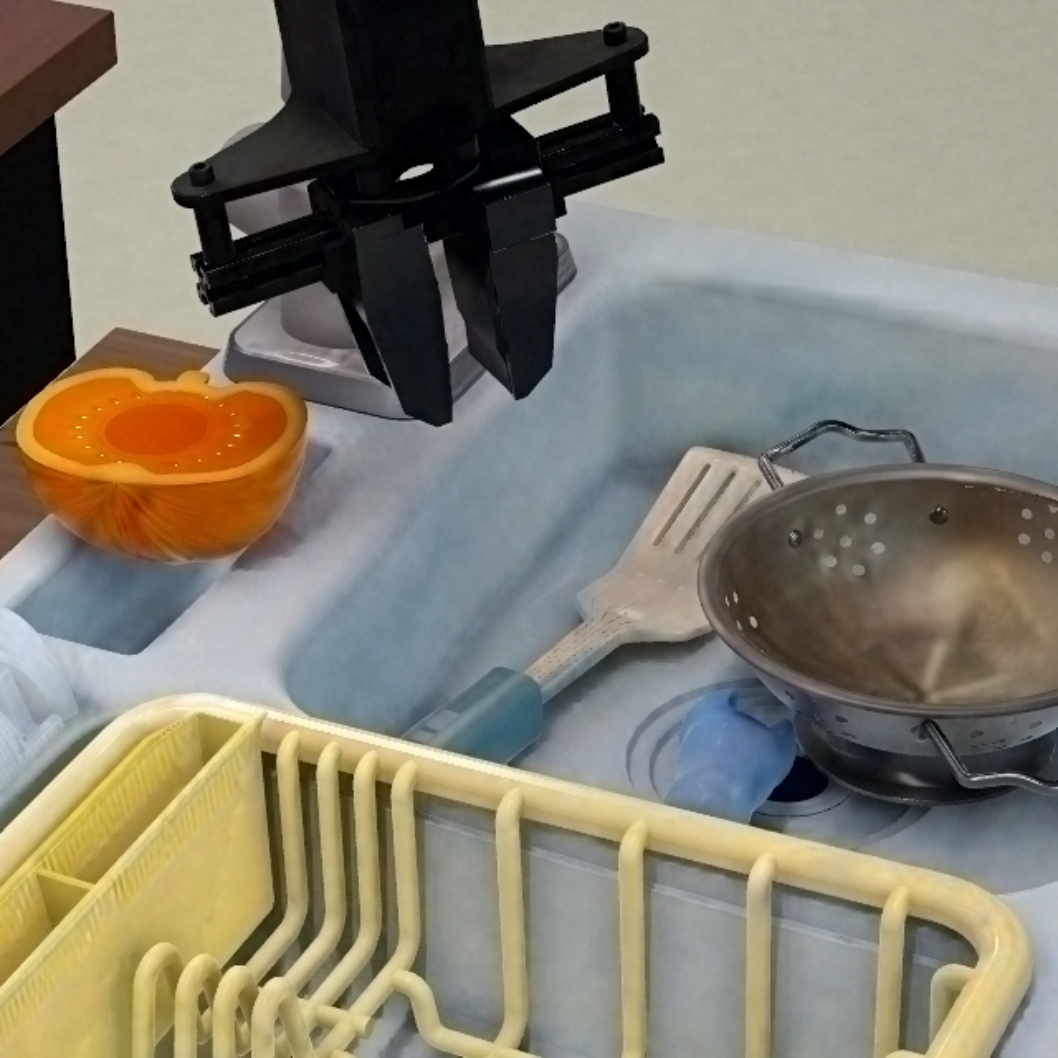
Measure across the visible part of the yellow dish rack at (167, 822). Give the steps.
Actual span ≈ 5.9 cm
Edges: (426, 745), (426, 1041)
Span in pixels = 1041 − 745 = 296 px
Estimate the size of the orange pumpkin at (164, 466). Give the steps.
Actual span ≈ 5.8 cm
Edges: (23, 462), (300, 470)
Span in pixels = √((300 − 23)² + (470 − 462)²) = 277 px
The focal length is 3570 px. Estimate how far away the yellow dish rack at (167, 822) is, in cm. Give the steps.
Distance = focal length × actual span ÷ span in pixels = 3570 × 5.9 ÷ 296 = 71.2 cm
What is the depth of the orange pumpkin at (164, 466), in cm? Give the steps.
Distance = focal length × actual span ÷ span in pixels = 3570 × 5.8 ÷ 277 = 74.8 cm
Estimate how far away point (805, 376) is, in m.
0.86
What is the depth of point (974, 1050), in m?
0.60
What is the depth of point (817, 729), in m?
0.79
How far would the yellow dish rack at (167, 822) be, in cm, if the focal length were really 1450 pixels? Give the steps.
Distance = focal length × actual span ÷ span in pixels = 1450 × 5.9 ÷ 296 = 28.9 cm
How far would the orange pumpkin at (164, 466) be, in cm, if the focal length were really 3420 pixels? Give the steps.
Distance = focal length × actual span ÷ span in pixels = 3420 × 5.8 ÷ 277 = 71.6 cm
